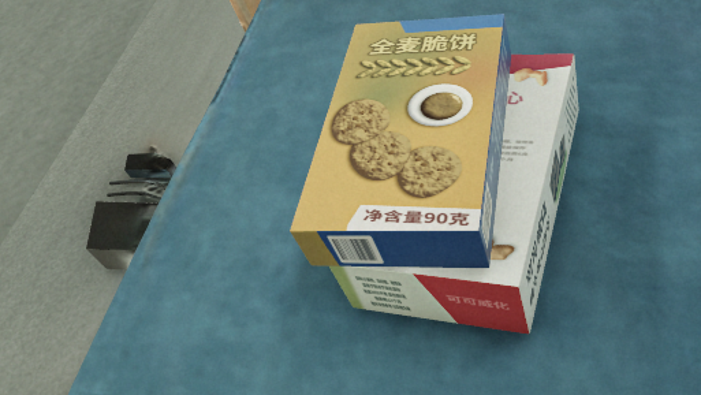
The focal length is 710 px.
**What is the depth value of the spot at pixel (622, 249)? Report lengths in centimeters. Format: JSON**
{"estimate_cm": 36.3}

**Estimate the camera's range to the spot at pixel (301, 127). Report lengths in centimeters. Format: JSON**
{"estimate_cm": 49.5}

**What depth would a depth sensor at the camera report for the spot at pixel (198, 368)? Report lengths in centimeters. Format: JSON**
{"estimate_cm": 39.5}

